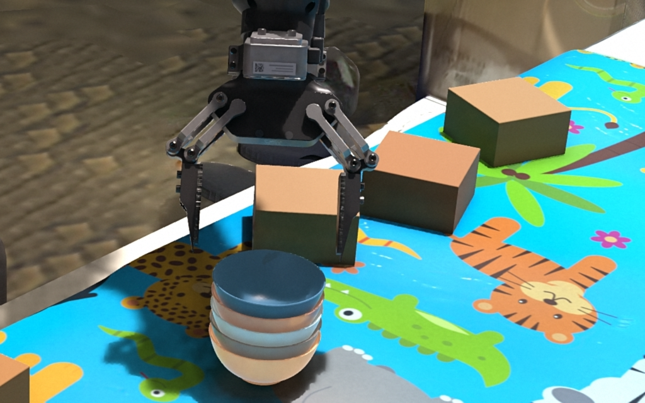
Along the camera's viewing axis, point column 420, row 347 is 4.2 feet out.
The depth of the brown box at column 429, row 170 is 4.8 feet.
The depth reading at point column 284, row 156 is 8.3 feet.
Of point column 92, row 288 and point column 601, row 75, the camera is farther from point column 601, row 75.
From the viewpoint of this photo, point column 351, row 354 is 4.2 feet away.
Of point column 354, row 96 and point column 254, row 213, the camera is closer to point column 254, row 213.
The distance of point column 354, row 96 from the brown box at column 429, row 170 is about 4.2 feet.
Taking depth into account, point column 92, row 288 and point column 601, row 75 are 2.2 feet apart.
